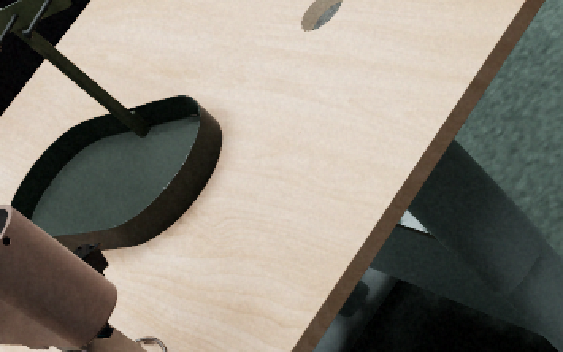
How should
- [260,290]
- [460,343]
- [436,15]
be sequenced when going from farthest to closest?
1. [460,343]
2. [436,15]
3. [260,290]

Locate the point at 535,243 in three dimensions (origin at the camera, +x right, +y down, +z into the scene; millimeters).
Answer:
(216, 57, 932)

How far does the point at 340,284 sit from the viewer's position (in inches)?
30.19

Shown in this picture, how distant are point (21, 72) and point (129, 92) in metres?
1.25

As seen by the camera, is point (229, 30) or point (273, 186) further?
point (229, 30)

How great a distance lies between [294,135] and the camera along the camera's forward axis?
0.92 meters

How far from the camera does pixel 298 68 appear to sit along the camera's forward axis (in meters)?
0.98

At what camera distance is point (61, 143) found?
117.8 cm

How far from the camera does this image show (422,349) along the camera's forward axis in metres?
1.62

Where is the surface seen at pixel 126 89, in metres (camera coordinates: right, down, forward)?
(-0.173, -0.096, 1.213)

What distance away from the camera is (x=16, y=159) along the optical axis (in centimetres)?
130.6

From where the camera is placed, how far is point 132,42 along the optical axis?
1.28 m

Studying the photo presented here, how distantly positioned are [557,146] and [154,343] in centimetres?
98.0

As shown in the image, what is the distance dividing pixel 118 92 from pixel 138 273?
1.074 ft

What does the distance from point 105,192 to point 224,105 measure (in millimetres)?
156

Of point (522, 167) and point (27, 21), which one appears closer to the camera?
point (27, 21)

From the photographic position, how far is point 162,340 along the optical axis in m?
0.87
